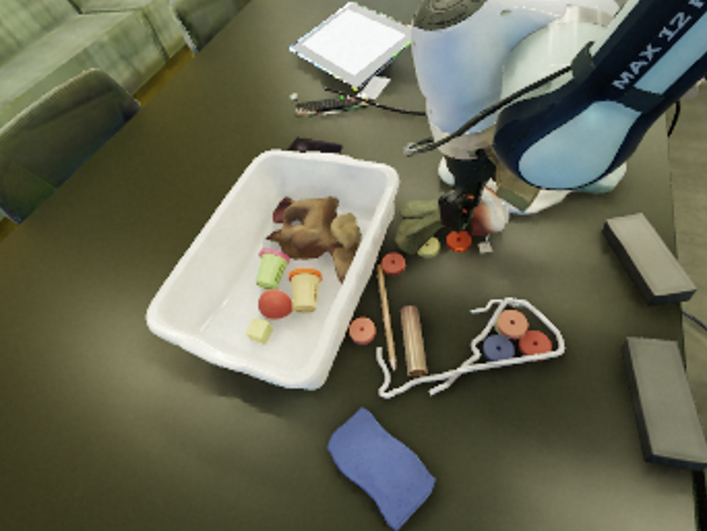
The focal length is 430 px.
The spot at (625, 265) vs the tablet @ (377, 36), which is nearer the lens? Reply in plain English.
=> Comparing the spot at (625, 265) and the tablet @ (377, 36), the smaller distance from the camera belongs to the spot at (625, 265).
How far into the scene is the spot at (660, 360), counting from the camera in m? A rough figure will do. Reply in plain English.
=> The distance from the camera to the spot at (660, 360) comes out to 0.52 m.
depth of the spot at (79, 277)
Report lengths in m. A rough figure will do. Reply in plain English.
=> The spot at (79, 277) appears at a camera distance of 0.79 m.
